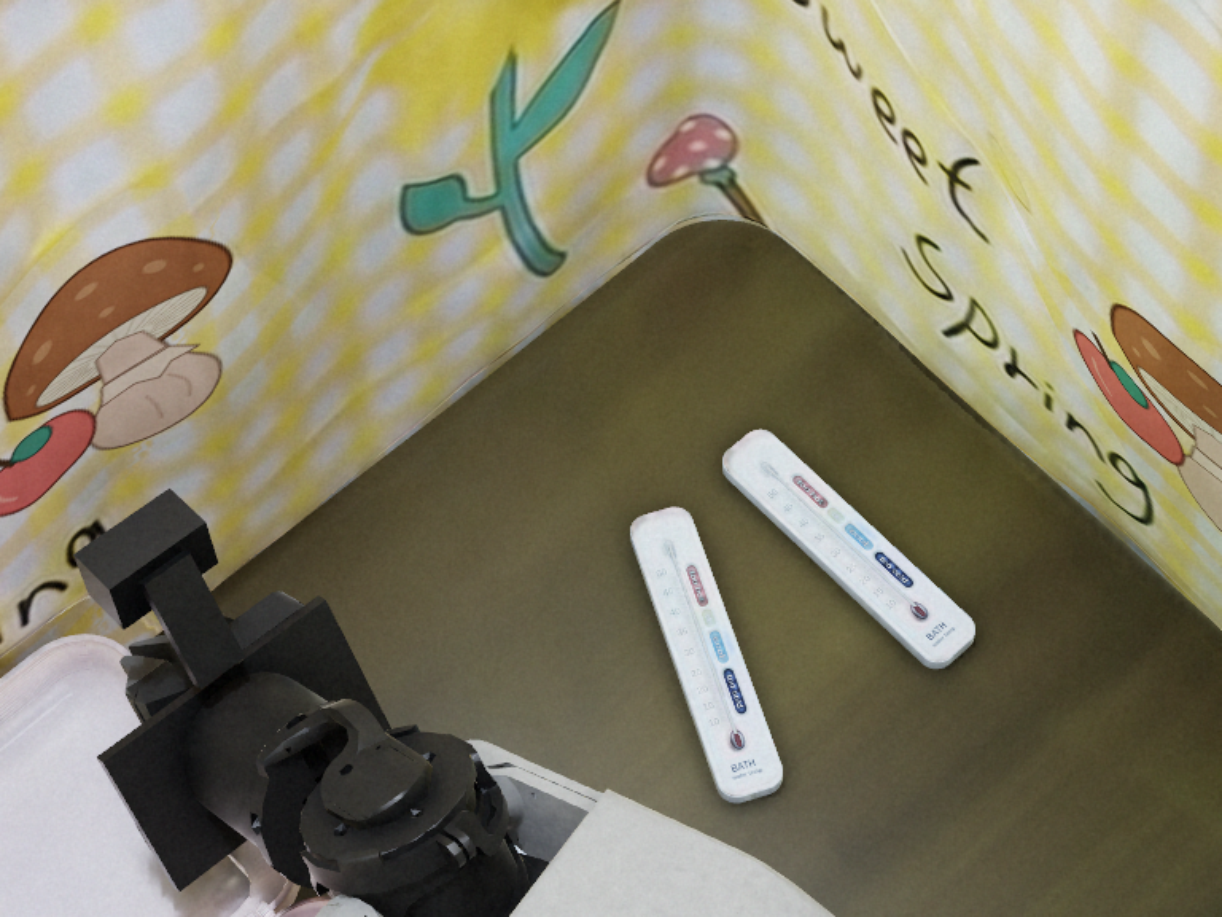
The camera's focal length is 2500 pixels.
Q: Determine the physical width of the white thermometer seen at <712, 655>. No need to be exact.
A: 0.03 meters
